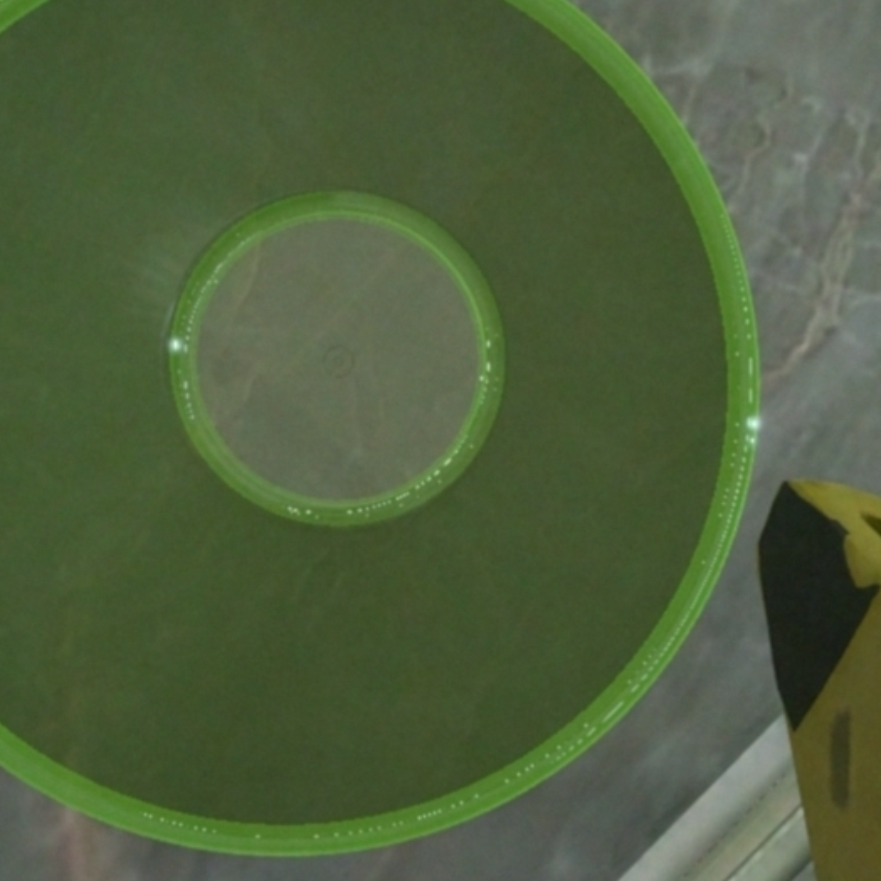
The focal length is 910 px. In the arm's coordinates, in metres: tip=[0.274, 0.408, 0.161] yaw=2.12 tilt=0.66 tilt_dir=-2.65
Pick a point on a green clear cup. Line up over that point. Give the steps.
Green clear cup: at (380, 246)
Spot straight below the gripper: (366, 442)
Offset right in the picture ≈ 0.003 m
Offset up in the picture ≈ 0.035 m
Picture right, in the arm's axes = (cos(yaw), sin(yaw)) = (cos(2.12), sin(2.12)) = (-0.522, 0.853)
Picture up, in the arm's axes = (-sin(yaw), cos(yaw)) = (-0.853, -0.522)
Move = offset right × picture right + offset up × picture up = 0.003 × (-0.522, 0.853) + 0.035 × (-0.853, -0.522) = (-0.031, -0.016) m
Target = tip + move = (0.274, 0.408) + (-0.031, -0.016) = (0.243, 0.392) m
Length of the move = √((-0.031)² + (-0.016)²) = 0.035 m
Lined up already (within 0.02 m)? 0.035 ≥ 0.02, so no
